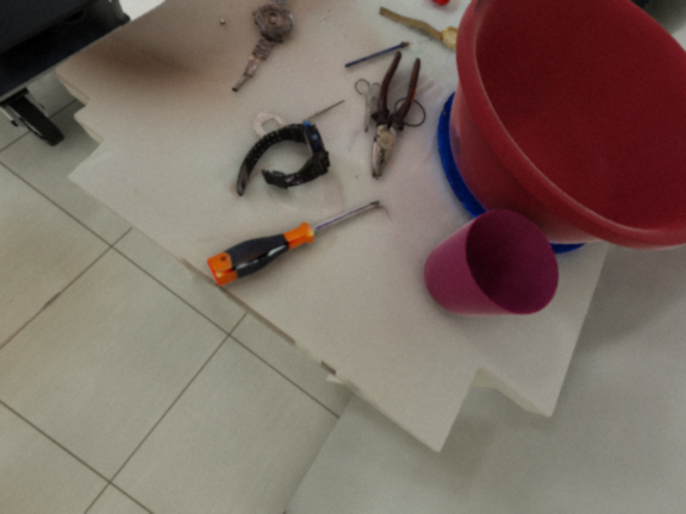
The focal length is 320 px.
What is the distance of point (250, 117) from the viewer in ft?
1.224

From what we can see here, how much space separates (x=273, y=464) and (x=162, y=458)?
0.302 metres

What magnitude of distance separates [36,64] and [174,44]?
71.1 centimetres

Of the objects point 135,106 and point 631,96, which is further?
point 631,96

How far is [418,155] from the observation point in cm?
42.7

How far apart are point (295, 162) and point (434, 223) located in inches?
7.34

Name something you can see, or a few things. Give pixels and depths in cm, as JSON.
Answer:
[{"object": "gold watch", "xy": [451, 31], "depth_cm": 50.4}, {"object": "brown handled pliers", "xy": [397, 121], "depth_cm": 41.1}, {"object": "pink plastic cup", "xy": [493, 265], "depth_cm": 38.4}, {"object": "black sport watch", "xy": [311, 138], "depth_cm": 32.9}, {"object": "silver watch", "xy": [281, 23], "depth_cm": 41.9}]

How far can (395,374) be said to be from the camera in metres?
0.337

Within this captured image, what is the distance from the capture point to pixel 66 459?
77.7cm

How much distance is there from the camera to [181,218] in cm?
31.9

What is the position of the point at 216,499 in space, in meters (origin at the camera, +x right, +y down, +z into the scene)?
(-0.348, 0.662, 0.845)

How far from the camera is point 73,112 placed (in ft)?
3.335

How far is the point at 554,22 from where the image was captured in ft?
1.420

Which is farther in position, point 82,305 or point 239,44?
point 82,305

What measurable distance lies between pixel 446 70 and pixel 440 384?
0.445 metres

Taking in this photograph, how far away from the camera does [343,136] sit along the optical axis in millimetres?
402

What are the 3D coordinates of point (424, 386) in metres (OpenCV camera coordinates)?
(0.086, 0.138, 0.342)
